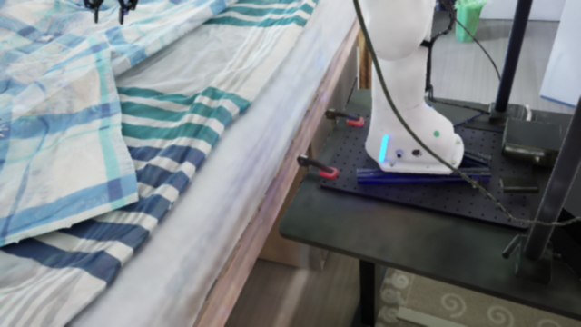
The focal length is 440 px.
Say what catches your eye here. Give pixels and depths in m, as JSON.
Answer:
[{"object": "mattress", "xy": [173, 289], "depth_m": 0.719}]

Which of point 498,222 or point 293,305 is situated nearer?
point 498,222

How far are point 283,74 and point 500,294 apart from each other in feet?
2.195

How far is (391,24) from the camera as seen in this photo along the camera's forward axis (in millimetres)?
748

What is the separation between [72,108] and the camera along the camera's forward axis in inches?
39.59

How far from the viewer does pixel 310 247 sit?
1.834 meters

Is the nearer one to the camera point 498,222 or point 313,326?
point 498,222

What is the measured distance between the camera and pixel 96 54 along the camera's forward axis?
3.804 feet

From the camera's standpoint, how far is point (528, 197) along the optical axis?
95.4 cm

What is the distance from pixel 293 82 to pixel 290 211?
0.330 meters

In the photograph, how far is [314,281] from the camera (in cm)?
190.2

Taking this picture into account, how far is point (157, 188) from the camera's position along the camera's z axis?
2.558 feet

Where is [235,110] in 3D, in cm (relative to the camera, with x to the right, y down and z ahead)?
(-11.7, -11.3, 94.6)

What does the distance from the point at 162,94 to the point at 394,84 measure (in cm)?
53.8

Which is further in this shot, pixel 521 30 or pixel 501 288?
pixel 521 30

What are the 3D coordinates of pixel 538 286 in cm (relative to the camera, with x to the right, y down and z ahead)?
(45.5, 22.5, 81.3)

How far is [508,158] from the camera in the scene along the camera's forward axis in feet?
3.442

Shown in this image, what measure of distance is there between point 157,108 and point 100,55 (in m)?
0.286
